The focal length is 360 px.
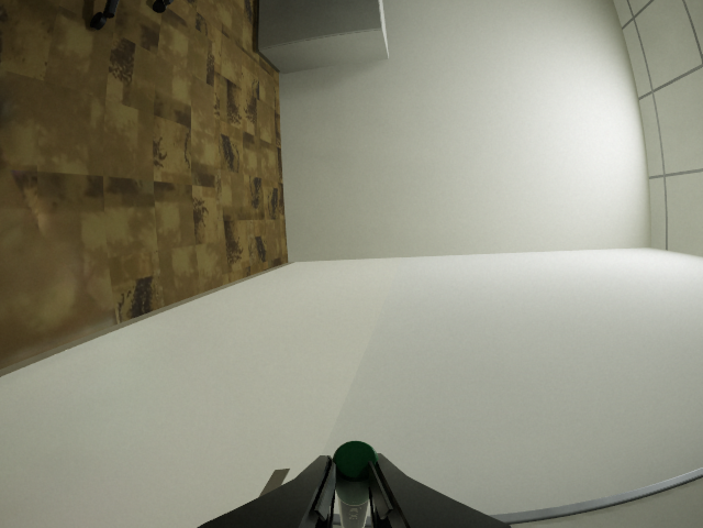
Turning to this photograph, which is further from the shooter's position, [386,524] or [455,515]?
[386,524]

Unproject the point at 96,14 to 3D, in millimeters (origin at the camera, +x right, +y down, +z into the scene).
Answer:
(-783, -762, 733)

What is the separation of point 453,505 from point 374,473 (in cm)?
3.4

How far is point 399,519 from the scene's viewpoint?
0.225 ft

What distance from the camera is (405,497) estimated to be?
0.077 meters

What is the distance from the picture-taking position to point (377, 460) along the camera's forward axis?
115mm

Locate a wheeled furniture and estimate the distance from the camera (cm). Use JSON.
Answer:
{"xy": [112, 4], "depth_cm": 72.2}

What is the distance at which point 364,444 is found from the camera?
119 mm

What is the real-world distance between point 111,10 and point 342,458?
1.242 m

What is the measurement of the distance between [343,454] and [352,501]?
3.1 cm

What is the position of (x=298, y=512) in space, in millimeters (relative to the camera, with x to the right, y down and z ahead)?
(-12, 56, 69)

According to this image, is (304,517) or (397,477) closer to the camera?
(304,517)

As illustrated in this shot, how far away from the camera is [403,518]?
6.5 centimetres

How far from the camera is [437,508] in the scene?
0.069m

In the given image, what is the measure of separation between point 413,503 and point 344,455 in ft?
0.153

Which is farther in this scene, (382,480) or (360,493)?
(360,493)

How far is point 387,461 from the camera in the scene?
0.113m

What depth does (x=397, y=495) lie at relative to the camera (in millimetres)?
79
